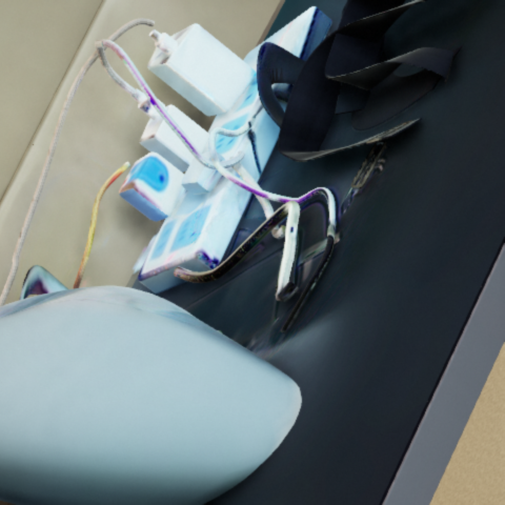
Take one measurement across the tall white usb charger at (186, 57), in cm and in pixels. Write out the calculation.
Actual span ≈ 8.3 cm
Endpoints: (152, 30), (238, 98)
Apparent span = √((238 − 152)² + (98 − 30)²) = 110 px
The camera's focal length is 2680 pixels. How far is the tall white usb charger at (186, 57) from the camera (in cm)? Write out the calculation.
Depth = focal length × actual span / apparent span = 2680 × 8.3 / 110 = 202.2 cm
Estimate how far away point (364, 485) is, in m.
1.548
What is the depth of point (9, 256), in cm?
192.9
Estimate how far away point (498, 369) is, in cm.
297.2
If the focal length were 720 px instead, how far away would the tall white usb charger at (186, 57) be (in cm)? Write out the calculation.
Depth = focal length × actual span / apparent span = 720 × 8.3 / 110 = 54.3 cm
